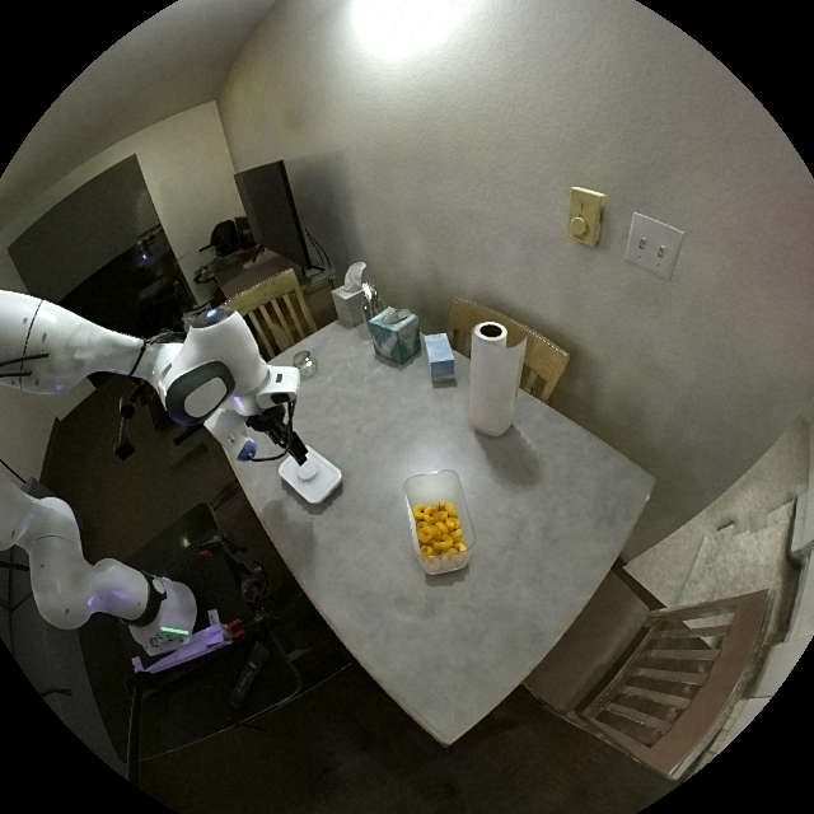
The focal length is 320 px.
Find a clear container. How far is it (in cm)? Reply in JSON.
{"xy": [420, 490], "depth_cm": 60.3}
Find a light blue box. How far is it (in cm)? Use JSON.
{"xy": [440, 358], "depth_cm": 87.6}
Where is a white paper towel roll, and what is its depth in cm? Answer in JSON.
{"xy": [503, 378], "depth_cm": 63.1}
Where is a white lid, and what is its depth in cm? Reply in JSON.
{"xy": [308, 476], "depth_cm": 71.5}
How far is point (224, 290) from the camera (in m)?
1.822
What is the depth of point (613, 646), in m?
0.595
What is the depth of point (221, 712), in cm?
39.1
